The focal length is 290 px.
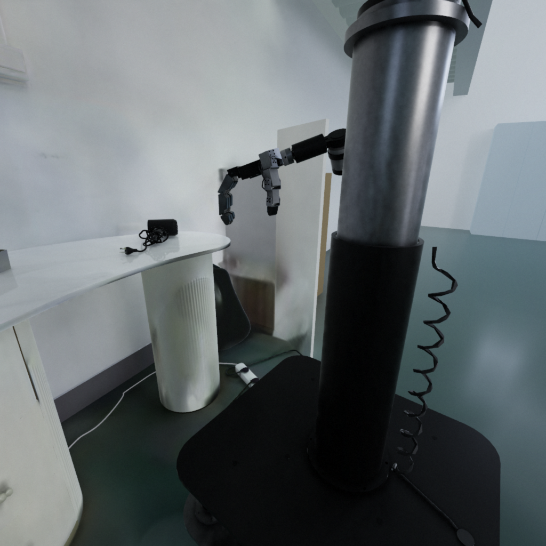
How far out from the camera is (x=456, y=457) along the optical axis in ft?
2.258

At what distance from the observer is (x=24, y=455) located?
2.213ft

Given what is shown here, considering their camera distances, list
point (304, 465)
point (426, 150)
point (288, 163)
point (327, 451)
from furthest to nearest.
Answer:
point (288, 163)
point (304, 465)
point (327, 451)
point (426, 150)

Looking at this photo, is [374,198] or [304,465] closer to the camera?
[374,198]

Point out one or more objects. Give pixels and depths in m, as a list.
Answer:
- black hair dryer (158, 225): 1.194 m
- white power strip (243, 375): 1.485 m

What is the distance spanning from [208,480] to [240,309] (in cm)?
119.4

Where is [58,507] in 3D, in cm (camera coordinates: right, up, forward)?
(-58.6, -64.3, 78.4)

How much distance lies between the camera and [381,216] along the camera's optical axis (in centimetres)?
43.8

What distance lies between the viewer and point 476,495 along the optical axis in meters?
0.608

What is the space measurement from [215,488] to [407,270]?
597 millimetres

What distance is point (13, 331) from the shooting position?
64.3 cm

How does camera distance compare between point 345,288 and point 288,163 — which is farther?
point 288,163

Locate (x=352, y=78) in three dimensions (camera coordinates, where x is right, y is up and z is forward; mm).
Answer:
(119, 291, 429)

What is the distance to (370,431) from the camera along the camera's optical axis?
1.857ft

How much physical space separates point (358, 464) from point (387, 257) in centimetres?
44.9

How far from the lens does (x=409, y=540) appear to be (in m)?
0.531

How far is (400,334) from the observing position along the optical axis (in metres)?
0.506

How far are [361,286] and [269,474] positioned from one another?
48.8 centimetres
